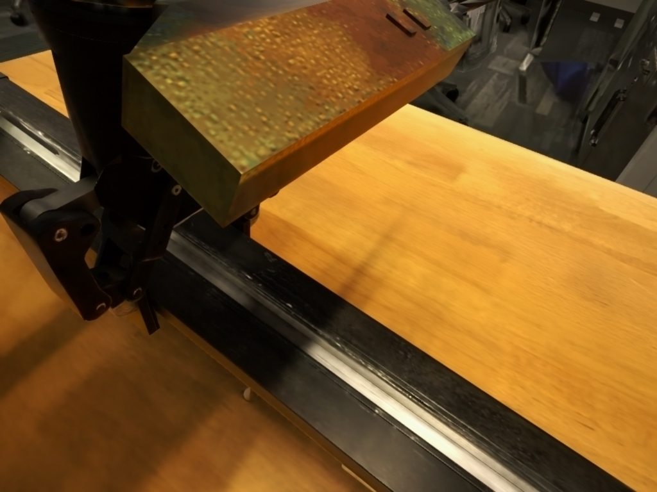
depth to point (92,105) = 14.7cm
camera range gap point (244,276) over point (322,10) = 11.5cm
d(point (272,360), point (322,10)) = 15.3cm
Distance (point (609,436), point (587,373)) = 4.5cm
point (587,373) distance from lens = 30.3cm
